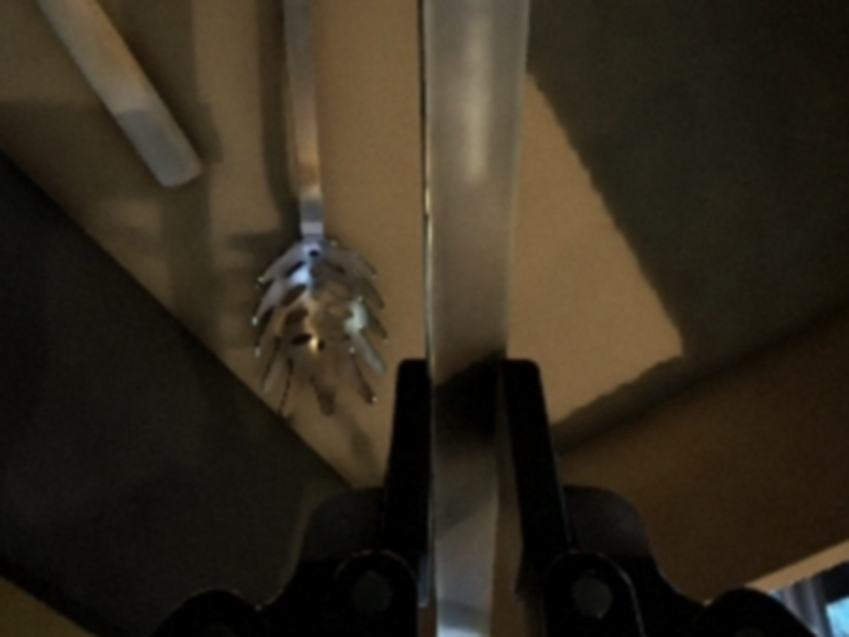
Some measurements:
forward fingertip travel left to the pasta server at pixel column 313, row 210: 12.5cm
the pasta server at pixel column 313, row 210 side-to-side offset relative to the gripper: Left: 5.7cm
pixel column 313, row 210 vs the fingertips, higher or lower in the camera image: Higher
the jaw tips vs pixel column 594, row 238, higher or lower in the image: Lower
